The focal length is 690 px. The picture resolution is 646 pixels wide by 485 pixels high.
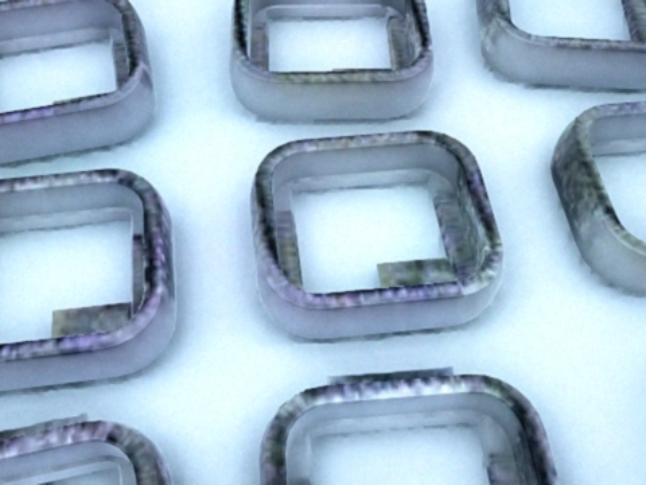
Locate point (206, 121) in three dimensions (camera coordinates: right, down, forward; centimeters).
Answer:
(-2.8, -2.9, 16.6)

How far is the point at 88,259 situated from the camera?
146 mm

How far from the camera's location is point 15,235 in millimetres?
148

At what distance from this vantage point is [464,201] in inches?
5.76

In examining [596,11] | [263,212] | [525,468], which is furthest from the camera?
[596,11]

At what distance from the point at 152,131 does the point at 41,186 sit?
1.32 inches

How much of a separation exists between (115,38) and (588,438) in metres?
0.14

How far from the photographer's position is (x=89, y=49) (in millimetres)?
178

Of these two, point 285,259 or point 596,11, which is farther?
point 596,11

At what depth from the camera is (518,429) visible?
0.12m

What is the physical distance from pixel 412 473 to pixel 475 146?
7.8 cm

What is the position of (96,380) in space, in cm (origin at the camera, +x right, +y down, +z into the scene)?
(-4.4, 2.7, 13.2)

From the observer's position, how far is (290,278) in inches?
5.54

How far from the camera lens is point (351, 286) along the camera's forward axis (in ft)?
0.47

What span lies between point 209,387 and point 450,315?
0.05 m

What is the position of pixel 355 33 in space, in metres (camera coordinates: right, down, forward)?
(0.009, -0.056, 0.184)

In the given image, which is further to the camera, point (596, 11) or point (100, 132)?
point (596, 11)

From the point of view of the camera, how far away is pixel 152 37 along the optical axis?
181mm

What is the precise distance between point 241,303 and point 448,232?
46 mm

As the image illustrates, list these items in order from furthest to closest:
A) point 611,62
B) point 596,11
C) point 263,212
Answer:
point 596,11 → point 611,62 → point 263,212

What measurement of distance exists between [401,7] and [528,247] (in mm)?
73

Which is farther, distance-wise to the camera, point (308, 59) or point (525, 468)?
point (308, 59)

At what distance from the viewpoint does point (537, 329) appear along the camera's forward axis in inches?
5.53
